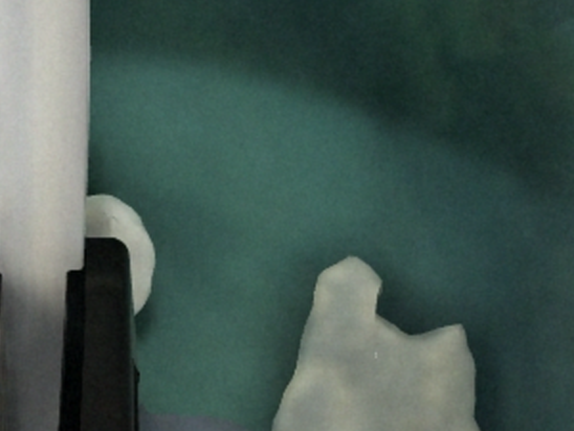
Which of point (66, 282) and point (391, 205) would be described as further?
point (391, 205)

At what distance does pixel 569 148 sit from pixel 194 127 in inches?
1.91

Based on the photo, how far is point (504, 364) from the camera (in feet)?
0.68

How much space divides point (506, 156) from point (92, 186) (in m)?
0.05

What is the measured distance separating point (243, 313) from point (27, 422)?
5.5 centimetres

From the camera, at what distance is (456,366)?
0.665 feet

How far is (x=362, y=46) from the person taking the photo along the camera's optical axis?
0.20 m

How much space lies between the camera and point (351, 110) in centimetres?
20.4

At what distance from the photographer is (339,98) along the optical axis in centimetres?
20.4

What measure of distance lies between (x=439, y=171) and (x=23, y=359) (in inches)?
2.71

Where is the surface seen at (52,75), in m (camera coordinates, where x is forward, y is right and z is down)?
(0.147, -0.022, -0.013)

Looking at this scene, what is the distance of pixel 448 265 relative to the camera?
0.679 feet

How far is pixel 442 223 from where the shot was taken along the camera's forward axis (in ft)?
0.68

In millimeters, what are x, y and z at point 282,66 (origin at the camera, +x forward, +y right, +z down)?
(203, -1, -20)

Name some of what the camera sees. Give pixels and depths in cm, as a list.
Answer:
- foam chip [375, 399]: 20.3 cm

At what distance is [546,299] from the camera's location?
202 mm

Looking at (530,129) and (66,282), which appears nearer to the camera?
(66,282)
